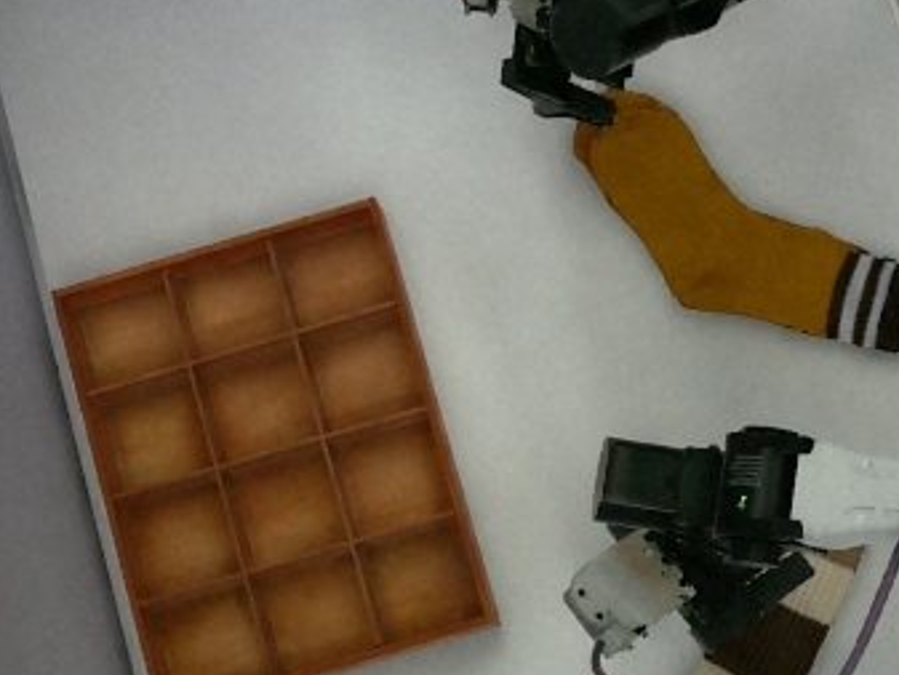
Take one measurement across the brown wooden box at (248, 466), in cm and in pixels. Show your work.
True span ≈ 26.2 cm
Opposite edges: (104, 508), (439, 412)
Apparent span = √((439 − 104)² + (508 − 412)²) = 348 px
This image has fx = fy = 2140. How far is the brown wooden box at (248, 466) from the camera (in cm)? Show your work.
Distance from the camera = focal length × true span ÷ apparent span = 2140 × 26.2 ÷ 348 = 161.1 cm
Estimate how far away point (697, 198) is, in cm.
169.3
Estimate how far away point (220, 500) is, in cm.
165.3
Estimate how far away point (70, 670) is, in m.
1.497
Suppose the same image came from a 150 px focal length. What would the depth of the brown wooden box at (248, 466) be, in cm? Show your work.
Distance from the camera = focal length × true span ÷ apparent span = 150 × 26.2 ÷ 348 = 11.3 cm
